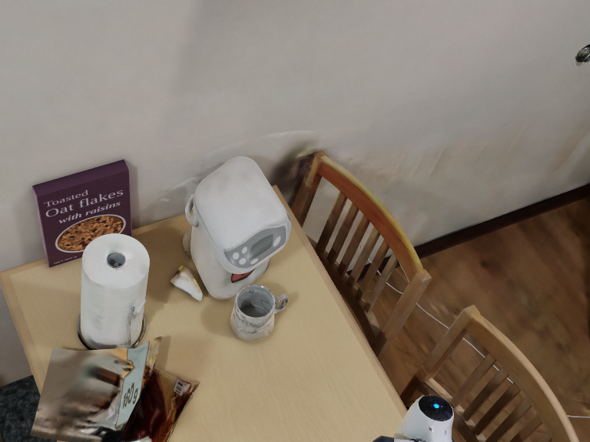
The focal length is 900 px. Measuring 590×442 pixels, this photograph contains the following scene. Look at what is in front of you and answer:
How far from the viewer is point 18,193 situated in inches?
79.04

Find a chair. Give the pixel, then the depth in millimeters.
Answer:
[339,173], 2389 millimeters

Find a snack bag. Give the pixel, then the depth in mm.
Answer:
[94,387], 1937 mm

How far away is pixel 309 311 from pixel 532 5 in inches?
38.64

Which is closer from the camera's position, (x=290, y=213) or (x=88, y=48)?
(x=88, y=48)

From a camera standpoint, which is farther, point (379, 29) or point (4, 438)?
point (4, 438)

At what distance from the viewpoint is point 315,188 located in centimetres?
250.4

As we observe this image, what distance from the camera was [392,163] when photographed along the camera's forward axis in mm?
2670

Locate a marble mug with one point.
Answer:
(256,301)

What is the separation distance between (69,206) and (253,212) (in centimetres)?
42.2

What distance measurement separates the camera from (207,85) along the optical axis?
200.9cm

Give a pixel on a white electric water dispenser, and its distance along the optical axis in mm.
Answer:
(223, 212), 2085 mm

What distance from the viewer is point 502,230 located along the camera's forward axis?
3.445 metres

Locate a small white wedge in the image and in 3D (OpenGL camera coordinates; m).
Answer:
(185,278), at (-0.268, -0.142, -2.217)

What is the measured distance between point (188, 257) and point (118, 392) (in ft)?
1.492

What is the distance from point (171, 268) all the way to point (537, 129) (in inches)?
52.80

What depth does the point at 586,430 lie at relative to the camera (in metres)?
3.005

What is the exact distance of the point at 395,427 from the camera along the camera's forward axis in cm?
209.3

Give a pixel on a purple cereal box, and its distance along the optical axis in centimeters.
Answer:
(78, 216), 211.2 centimeters

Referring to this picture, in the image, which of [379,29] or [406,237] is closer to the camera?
[379,29]

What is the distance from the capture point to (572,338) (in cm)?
320.4

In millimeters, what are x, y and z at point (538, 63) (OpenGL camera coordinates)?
(700, 453, -2594)

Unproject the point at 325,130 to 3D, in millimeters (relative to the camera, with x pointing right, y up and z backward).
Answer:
(79, 238, -2364)
